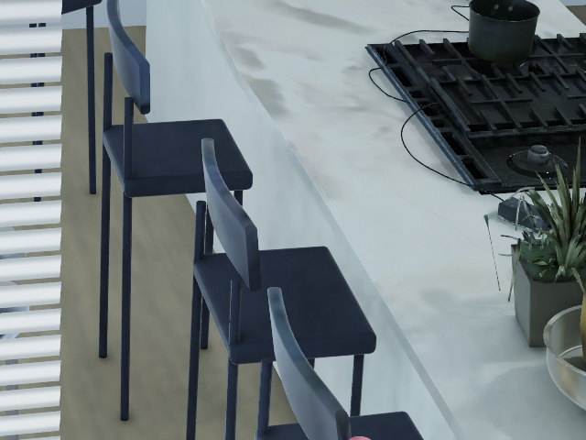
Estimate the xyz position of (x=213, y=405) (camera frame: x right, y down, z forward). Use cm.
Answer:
(-19.9, 46.7, 525.5)

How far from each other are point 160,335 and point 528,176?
4.716 feet

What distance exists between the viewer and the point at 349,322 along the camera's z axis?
4.335 m

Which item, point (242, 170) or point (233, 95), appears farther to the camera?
point (233, 95)

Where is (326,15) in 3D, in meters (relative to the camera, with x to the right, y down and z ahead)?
(0.083, -0.509, 5.185)

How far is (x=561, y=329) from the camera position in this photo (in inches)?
145.13

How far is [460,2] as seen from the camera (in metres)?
5.315

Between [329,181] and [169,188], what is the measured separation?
2.181ft

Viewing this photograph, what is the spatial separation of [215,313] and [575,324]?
0.933m

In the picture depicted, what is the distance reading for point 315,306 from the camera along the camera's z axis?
14.389ft

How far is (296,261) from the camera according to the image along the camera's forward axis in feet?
14.955

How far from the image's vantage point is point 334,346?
4.280 m

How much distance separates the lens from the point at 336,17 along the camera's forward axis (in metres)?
5.173

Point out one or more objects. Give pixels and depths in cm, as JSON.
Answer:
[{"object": "stovetop grate", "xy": [426, 49], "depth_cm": 494.9}, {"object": "pot", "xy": [507, 27], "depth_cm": 483.6}, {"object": "green plant", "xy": [553, 283], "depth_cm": 356.4}, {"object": "bar stool", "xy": [319, 408], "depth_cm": 352.7}]

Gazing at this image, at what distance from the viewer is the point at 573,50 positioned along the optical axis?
5.089 meters

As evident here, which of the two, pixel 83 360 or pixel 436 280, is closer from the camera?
pixel 436 280

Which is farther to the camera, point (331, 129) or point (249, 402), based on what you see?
point (249, 402)

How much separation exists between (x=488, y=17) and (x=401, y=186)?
0.672 metres
